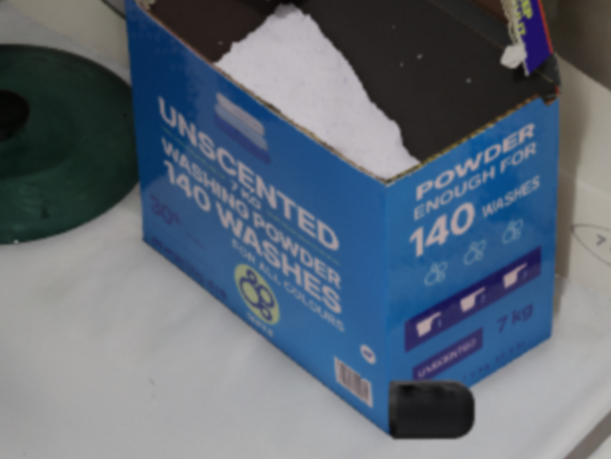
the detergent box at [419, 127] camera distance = 2.32 meters.
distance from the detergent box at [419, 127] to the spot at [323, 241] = 0.18 meters.
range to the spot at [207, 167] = 2.26 meters.
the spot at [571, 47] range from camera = 2.75 meters.
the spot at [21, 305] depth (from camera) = 2.35 meters.
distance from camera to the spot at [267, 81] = 2.36 meters.
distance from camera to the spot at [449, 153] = 2.11 meters.
